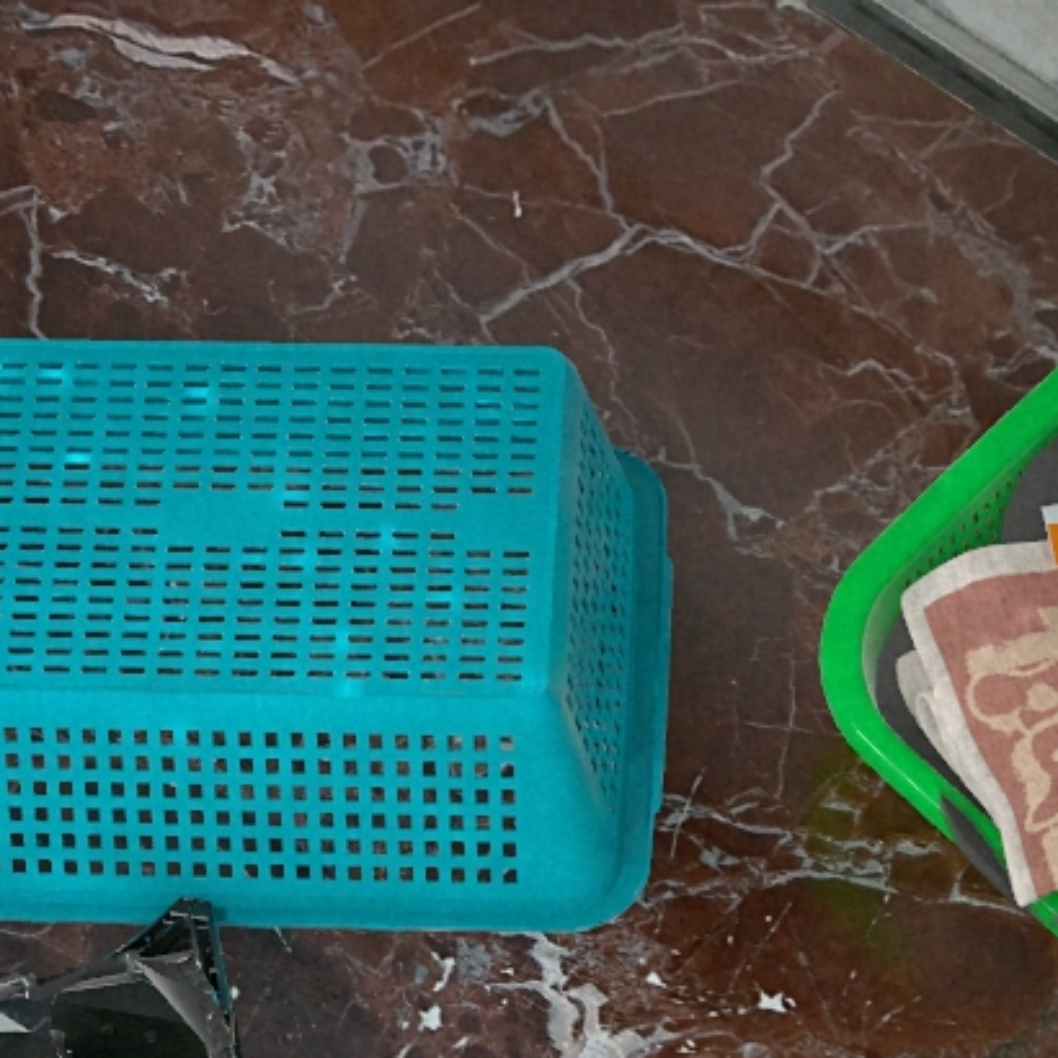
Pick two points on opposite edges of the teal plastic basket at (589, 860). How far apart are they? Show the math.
True size ≈ 24.6 cm
Edge pixels: (225, 926), (236, 343)
Size in the image = √((236 − 225)² + (926 − 343)²) = 583 px
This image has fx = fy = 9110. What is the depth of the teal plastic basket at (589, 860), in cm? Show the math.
Distance from the camera = focal length × true size ÷ size in the image = 9110 × 24.6 ÷ 583 = 384.4 cm
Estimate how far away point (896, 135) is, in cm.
394.6
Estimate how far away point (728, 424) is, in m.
3.90
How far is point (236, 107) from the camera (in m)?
3.96
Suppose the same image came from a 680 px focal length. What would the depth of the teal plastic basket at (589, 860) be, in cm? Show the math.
Distance from the camera = focal length × true size ÷ size in the image = 680 × 24.6 ÷ 583 = 28.7 cm
